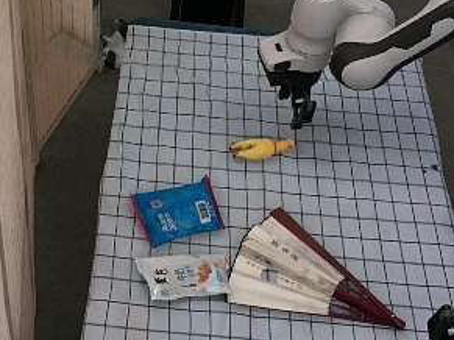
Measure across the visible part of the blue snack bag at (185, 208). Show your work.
True size ≈ 15.8 cm
Edges: (138, 221), (215, 201)
Apparent size = sqrt((215 - 138)^2 + (221 - 201)^2) = 80 px
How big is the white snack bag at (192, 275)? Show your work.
True size ≈ 15.7 cm
Edges: (145, 278), (229, 273)
Apparent size = sqrt((229 - 145)^2 + (278 - 273)^2) = 84 px
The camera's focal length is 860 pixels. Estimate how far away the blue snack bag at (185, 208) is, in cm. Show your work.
Depth = focal length * true size / apparent size = 860 * 15.8 / 80 = 169.8 cm
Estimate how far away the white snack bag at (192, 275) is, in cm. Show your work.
Depth = focal length * true size / apparent size = 860 * 15.7 / 84 = 160.7 cm
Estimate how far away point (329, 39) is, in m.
1.530
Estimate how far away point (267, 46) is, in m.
1.585
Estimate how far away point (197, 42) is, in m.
2.048
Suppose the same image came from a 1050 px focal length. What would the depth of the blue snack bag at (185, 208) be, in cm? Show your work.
Depth = focal length * true size / apparent size = 1050 * 15.8 / 80 = 207.4 cm
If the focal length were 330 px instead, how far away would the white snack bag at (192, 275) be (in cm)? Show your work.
Depth = focal length * true size / apparent size = 330 * 15.7 / 84 = 61.7 cm
